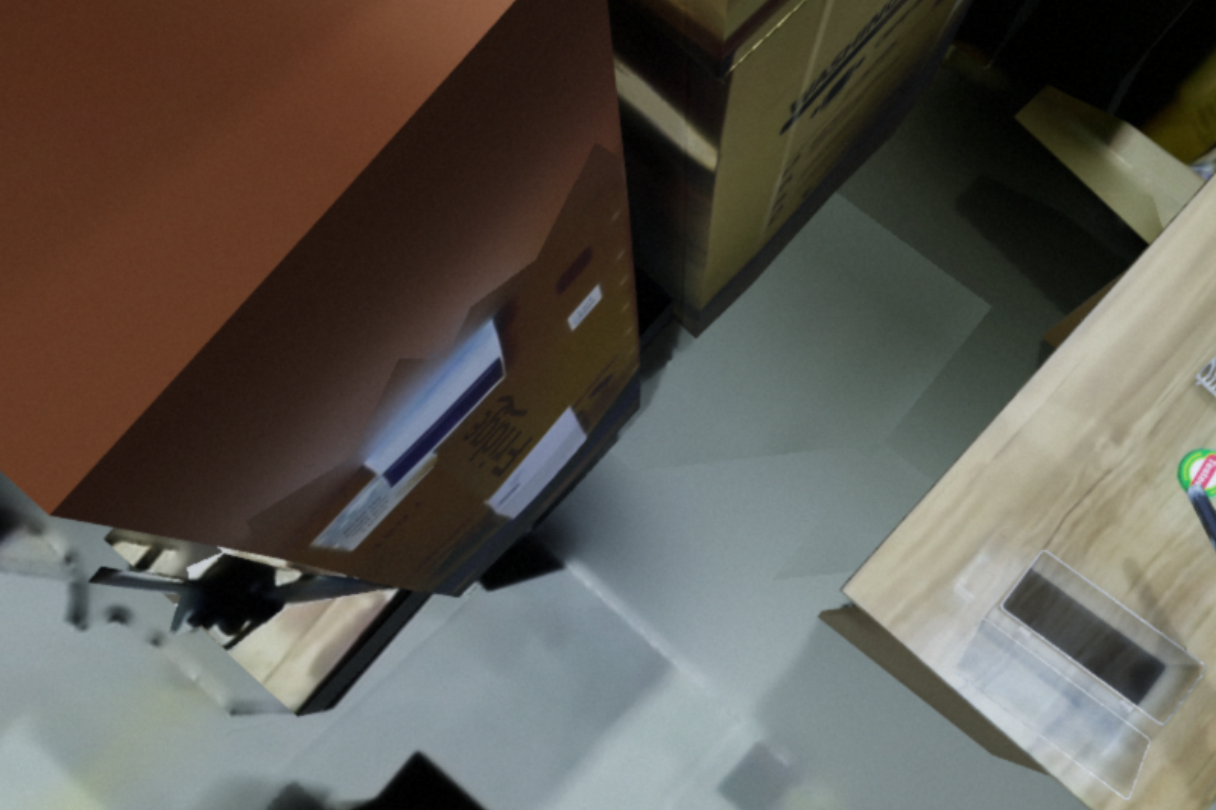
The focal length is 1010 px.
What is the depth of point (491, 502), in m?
1.709
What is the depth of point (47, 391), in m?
0.703
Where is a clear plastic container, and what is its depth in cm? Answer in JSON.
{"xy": [1061, 623], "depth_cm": 149.0}
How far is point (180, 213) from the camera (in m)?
0.707
